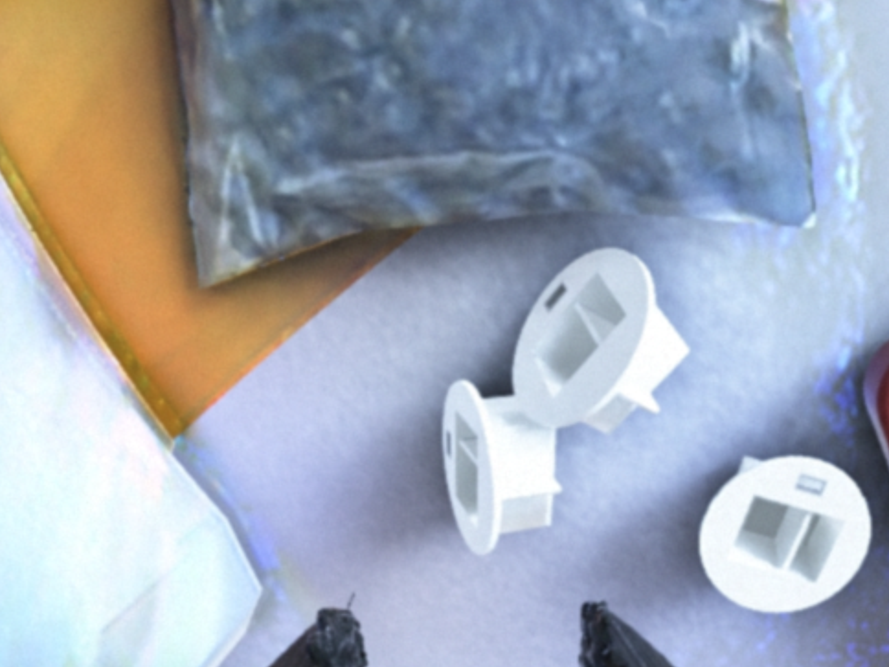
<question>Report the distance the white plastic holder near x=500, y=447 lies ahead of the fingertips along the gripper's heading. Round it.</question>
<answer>3 cm</answer>
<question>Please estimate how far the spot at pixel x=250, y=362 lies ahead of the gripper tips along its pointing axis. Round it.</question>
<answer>7 cm</answer>
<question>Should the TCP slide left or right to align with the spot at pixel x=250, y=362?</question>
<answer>left</answer>
